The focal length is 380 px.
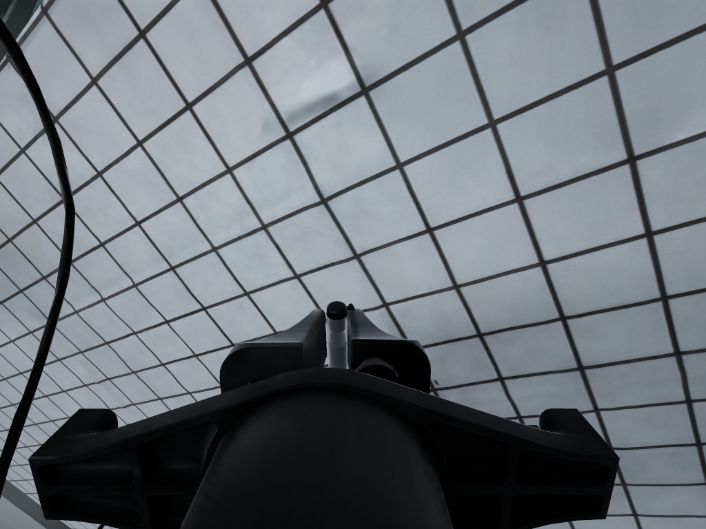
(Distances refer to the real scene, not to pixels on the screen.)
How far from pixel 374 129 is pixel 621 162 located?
0.112m

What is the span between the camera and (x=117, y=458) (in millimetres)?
98

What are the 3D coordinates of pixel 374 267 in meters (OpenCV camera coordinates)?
(0.013, 0.002, 0.233)

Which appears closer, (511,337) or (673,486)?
(511,337)

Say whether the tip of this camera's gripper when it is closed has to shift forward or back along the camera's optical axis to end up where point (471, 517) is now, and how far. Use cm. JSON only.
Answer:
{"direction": "back", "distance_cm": 8.0}

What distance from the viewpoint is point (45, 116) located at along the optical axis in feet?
0.541

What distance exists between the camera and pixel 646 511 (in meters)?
0.278

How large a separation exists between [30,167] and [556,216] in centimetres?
34.3

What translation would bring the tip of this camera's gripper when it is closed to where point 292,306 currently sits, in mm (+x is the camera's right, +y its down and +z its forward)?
(-35, -2, 86)

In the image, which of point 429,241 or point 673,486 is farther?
point 673,486

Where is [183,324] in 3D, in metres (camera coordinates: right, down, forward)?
(-0.139, 0.050, 0.313)

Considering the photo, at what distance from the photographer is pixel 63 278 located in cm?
18.4

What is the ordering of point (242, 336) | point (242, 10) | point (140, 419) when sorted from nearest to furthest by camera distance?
point (242, 10) < point (242, 336) < point (140, 419)

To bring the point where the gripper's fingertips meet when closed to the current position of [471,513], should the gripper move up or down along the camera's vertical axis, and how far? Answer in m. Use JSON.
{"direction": "down", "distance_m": 0.036}

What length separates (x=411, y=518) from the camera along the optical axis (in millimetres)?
63

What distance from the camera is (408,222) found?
0.211 metres

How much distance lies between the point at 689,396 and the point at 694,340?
0.042m

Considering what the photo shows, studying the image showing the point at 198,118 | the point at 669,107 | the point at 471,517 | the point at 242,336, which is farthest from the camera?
the point at 242,336

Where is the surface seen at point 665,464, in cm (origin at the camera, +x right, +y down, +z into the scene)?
(20.5, 13.1, 25.0)

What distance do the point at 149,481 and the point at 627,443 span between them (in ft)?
0.933

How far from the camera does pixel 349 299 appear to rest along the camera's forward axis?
25.2cm

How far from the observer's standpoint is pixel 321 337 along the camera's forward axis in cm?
16.1

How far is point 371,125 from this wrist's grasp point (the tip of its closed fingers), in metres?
0.102

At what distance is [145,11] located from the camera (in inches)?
7.57

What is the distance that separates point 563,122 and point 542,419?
0.126 m

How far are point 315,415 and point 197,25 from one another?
7.77 inches

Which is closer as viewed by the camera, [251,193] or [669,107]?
[669,107]
